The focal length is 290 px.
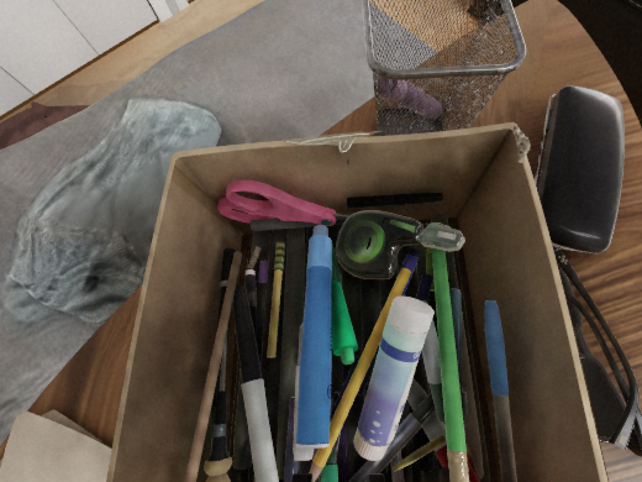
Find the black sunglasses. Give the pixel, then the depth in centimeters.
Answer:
(609,424), 18.0 centimeters

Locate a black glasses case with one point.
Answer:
(587, 114)

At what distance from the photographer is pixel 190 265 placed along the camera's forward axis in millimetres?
192

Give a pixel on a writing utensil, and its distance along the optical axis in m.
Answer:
(505, 444), 0.138 m

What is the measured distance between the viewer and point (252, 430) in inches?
6.17

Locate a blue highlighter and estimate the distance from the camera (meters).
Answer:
(310, 404), 0.144 meters

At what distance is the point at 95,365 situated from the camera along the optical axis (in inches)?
9.83

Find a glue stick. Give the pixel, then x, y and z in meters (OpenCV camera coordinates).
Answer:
(378,414), at (0.032, 0.094, 0.149)

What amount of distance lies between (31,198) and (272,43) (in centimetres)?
81.5

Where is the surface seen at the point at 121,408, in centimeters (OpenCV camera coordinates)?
(-8.7, 7.5, 13.3)

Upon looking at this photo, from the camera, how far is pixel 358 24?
1038mm

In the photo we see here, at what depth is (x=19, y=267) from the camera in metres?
0.778

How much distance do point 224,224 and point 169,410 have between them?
0.433ft

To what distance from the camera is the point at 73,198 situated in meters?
0.806

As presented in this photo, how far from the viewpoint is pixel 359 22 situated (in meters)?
1.041

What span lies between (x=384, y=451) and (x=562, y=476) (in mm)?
84

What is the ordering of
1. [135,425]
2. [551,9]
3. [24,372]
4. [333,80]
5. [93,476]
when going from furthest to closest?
[333,80]
[24,372]
[551,9]
[93,476]
[135,425]

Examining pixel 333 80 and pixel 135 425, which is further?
pixel 333 80

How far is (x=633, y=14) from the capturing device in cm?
112.4

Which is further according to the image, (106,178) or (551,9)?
(106,178)

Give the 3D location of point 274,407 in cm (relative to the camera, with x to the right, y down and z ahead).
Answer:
(-2.9, 11.2, 19.2)

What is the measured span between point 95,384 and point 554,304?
1.058 ft
